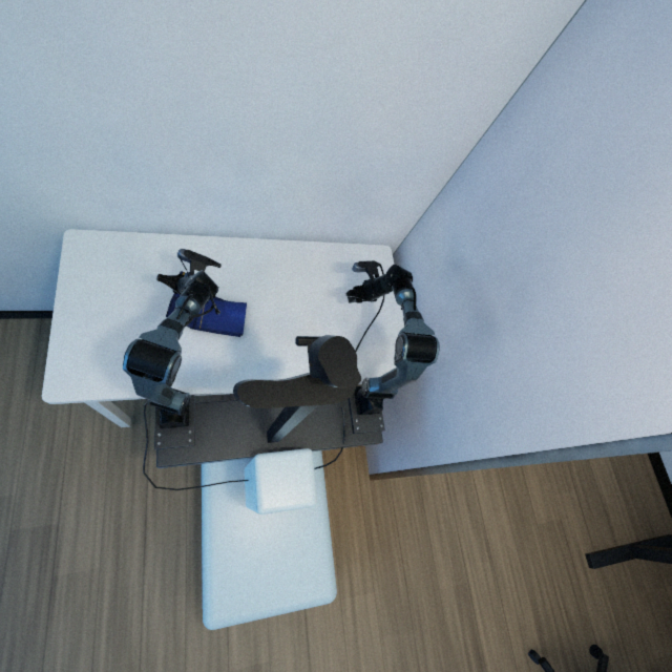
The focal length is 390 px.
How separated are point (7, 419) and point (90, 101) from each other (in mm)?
1475

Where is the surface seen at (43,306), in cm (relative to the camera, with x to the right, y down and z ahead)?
(-134.5, -13.8, 181.4)

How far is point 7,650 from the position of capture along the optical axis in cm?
145.8

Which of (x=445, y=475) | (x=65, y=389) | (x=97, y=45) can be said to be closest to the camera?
(x=97, y=45)

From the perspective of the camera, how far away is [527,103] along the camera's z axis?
3.328 ft

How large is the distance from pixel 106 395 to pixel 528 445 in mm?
1196

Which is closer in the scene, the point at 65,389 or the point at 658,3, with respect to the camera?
the point at 658,3

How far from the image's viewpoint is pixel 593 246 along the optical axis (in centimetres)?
84.5

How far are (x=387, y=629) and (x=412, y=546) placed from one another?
364 millimetres

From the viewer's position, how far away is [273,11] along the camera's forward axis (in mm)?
805

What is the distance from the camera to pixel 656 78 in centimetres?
72.4

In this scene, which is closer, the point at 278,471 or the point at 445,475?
the point at 278,471

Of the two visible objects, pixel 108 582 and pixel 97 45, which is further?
pixel 108 582

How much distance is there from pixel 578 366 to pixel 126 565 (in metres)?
1.832

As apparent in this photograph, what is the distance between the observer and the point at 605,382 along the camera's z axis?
82.3cm

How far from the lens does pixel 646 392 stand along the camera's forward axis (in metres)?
0.746

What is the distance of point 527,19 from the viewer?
2.890 ft

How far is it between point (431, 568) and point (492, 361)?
4.414 feet

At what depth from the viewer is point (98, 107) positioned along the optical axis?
0.953 metres

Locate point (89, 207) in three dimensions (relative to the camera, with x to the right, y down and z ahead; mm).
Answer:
(-788, -411, 1261)

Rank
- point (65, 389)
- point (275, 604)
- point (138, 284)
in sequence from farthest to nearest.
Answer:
point (275, 604) → point (138, 284) → point (65, 389)

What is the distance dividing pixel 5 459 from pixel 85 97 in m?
1.538

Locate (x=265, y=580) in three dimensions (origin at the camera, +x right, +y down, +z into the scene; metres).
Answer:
(-0.264, 0.909, 1.468)
